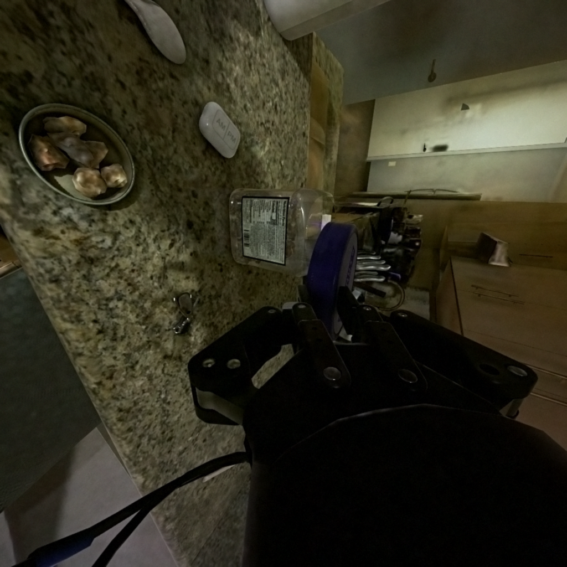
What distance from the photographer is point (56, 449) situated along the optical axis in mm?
502

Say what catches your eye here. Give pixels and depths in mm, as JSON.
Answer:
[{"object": "white pill box", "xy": [226, 142], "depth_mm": 291}, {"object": "white spoon", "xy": [165, 44], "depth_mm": 219}, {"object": "brownish irregular chunk", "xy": [42, 156], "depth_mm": 165}]

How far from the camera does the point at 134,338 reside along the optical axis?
0.880 feet

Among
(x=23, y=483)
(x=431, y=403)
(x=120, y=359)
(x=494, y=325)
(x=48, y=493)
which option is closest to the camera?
(x=431, y=403)

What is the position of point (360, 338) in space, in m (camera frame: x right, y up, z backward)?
(0.047, -0.033, -0.130)

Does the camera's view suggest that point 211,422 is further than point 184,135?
No

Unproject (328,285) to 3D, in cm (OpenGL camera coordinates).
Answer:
(3.4, -0.2, -16.1)

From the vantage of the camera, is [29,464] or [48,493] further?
[48,493]

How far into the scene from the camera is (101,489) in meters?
0.621

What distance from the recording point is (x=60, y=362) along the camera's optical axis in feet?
1.516

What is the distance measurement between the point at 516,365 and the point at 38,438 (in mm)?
787

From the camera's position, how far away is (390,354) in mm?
82

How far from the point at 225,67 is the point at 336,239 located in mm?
307

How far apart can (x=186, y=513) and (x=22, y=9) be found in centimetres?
71.8

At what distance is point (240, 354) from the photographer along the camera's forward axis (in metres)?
0.087

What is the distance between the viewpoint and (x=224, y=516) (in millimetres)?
552

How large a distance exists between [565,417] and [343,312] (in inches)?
29.19

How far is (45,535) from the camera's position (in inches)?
21.17
